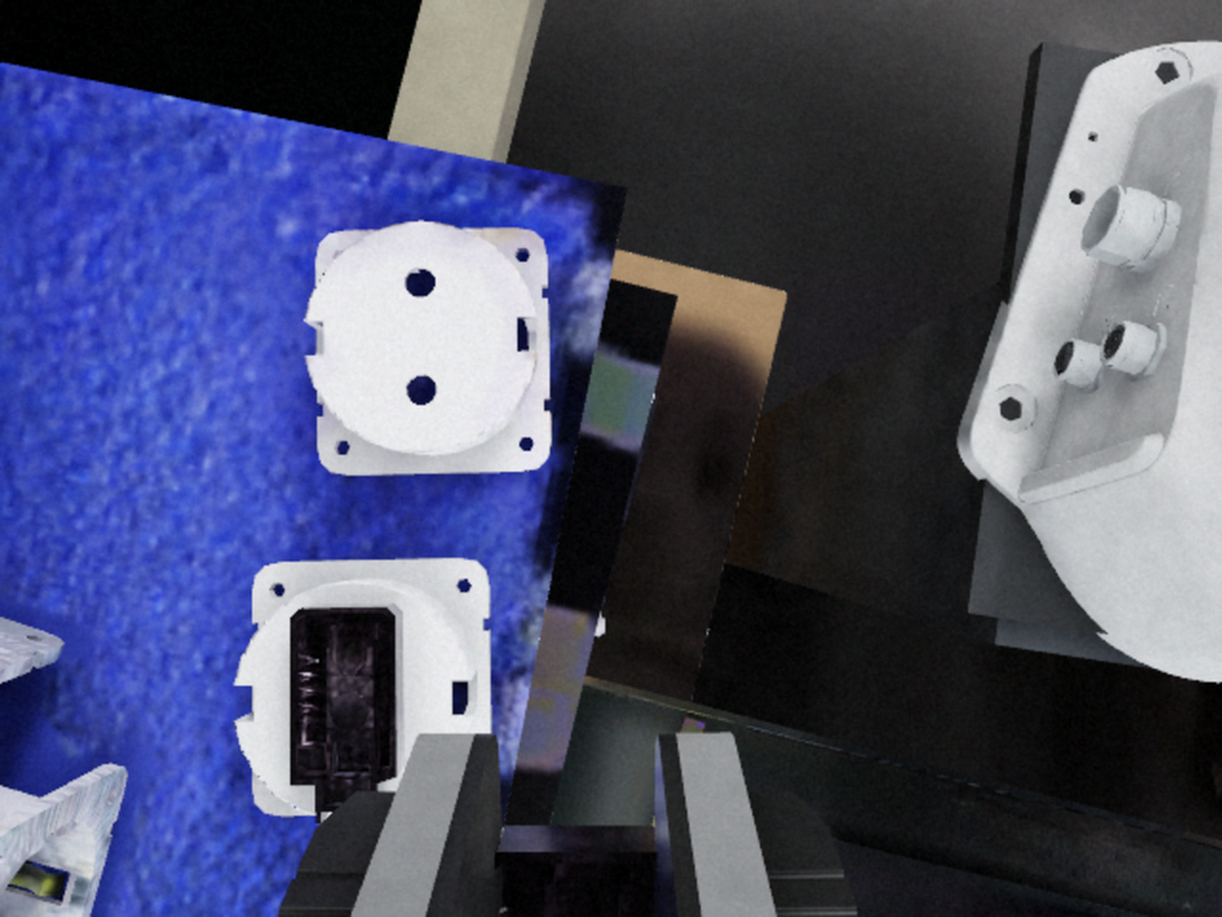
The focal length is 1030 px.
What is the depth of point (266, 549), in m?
0.198
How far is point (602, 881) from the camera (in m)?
0.097
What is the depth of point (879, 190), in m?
1.255
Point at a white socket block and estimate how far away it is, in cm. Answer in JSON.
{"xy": [476, 394], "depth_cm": 18.2}
